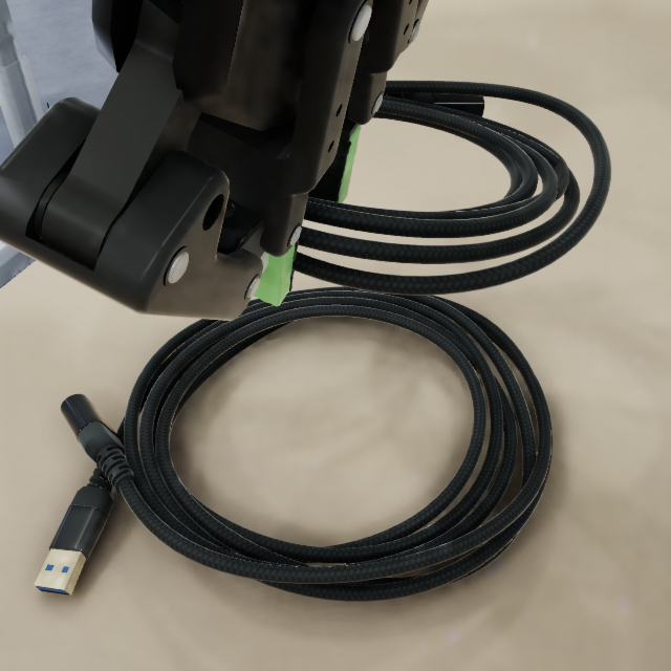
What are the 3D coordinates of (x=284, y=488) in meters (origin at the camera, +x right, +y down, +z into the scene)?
(-0.018, 0.053, 0.274)

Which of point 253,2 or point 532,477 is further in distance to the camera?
point 532,477

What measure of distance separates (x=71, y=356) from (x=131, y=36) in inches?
9.52

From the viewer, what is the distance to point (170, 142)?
0.110 m

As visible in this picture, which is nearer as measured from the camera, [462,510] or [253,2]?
[253,2]

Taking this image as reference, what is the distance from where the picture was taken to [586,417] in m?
0.294

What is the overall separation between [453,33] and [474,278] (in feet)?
1.511

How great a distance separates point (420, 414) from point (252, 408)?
0.212ft

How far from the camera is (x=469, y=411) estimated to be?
29.8 centimetres

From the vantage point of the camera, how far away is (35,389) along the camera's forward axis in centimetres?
31.5

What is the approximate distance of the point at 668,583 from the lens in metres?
0.241

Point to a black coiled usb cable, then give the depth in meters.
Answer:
[468, 121], 0.277 meters

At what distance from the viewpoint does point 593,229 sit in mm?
388

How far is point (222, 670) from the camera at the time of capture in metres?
0.225

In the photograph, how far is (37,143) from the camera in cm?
10.9

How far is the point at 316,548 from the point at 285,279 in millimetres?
87

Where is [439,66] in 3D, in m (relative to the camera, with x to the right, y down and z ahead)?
(0.072, -0.186, 0.545)

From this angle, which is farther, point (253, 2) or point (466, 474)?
point (466, 474)
